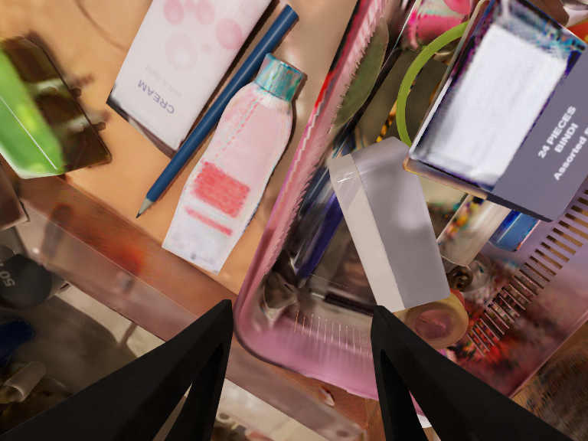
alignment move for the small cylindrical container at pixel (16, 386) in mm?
Move 230 mm to the left and 151 mm down.
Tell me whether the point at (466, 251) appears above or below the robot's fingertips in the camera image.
The point at (466, 251) appears above the robot's fingertips in the camera image.
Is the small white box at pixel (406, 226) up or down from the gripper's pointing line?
To aim directly at the small white box at pixel (406, 226), the end effector must shift, in its own frame, up.
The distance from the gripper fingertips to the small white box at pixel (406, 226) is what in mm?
Close to 67 mm.
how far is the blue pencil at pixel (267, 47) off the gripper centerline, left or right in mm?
Roughly 20 mm to the left for the blue pencil.
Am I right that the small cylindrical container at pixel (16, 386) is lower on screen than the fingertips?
Yes.
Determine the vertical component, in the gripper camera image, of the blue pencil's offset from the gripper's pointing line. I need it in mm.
90 mm up relative to the gripper axis.
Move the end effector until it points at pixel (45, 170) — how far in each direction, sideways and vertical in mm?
128 mm to the left and 36 mm up, roughly.
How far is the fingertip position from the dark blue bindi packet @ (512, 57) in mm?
Around 126 mm to the dark blue bindi packet @ (512, 57).
